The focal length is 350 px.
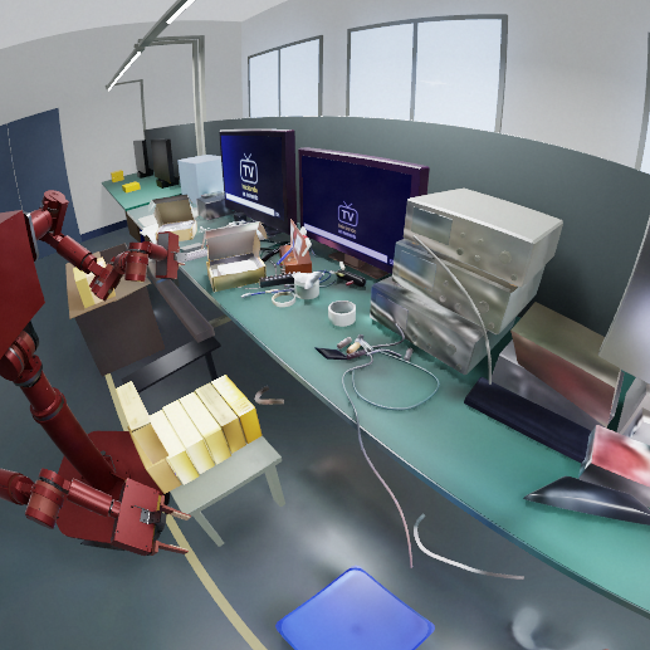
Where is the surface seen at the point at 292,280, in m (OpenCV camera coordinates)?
(-0.128, -0.171, 1.337)

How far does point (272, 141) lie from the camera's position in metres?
1.403

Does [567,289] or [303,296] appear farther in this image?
[303,296]

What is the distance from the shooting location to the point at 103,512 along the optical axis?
495mm

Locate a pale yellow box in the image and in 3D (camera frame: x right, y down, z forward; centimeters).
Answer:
(167, 433), at (-53.4, 37.1, 105.8)

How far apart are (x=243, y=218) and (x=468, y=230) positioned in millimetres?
1359

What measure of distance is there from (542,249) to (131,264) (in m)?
1.049

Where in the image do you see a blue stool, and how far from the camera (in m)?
(374, 639), 0.602 m

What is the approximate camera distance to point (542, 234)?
0.693 metres

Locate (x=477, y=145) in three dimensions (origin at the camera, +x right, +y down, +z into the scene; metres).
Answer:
(0.511, -0.604, 0.977)

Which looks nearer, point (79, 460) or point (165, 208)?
point (79, 460)

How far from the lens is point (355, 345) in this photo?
0.994m

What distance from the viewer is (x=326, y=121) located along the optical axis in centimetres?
145.1

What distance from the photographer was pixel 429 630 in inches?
23.76

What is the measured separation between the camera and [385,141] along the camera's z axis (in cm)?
125.9

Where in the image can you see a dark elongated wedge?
(571, 495)

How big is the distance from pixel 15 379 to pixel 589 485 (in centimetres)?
148.1

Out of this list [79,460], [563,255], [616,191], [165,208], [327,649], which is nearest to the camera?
[327,649]

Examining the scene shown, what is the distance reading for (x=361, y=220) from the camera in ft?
4.109

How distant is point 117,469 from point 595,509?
5.320 ft
